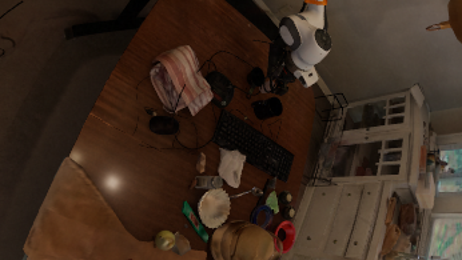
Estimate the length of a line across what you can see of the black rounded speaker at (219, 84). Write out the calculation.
True size ≈ 14.0 cm
Edges: (215, 70), (226, 105)
Size in the image = √((226 - 215)² + (105 - 70)²) = 37 px
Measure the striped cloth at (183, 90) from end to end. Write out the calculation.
True size ≈ 24.4 cm
Edges: (165, 50), (194, 115)
Size in the image = √((194 - 165)² + (115 - 50)²) = 71 px
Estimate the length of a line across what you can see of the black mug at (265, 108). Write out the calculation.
True size ≈ 12.4 cm
Edges: (253, 111), (281, 105)
Size in the image = √((281 - 253)² + (111 - 105)²) = 29 px
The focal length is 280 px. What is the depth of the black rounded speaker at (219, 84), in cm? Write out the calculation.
Distance = focal length · true size / size in the image = 280 · 14.0 / 37 = 105.9 cm
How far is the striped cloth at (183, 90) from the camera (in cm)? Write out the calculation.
Distance = focal length · true size / size in the image = 280 · 24.4 / 71 = 96.2 cm
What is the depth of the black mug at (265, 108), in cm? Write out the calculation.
Distance = focal length · true size / size in the image = 280 · 12.4 / 29 = 119.7 cm
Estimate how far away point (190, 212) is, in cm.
94.9
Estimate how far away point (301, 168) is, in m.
1.345
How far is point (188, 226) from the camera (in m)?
0.956
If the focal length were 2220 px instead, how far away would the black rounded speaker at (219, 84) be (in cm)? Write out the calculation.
Distance = focal length · true size / size in the image = 2220 · 14.0 / 37 = 840.0 cm
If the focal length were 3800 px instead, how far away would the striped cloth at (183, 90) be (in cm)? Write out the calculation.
Distance = focal length · true size / size in the image = 3800 · 24.4 / 71 = 1305.9 cm
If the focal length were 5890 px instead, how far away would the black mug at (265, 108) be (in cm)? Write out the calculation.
Distance = focal length · true size / size in the image = 5890 · 12.4 / 29 = 2518.5 cm
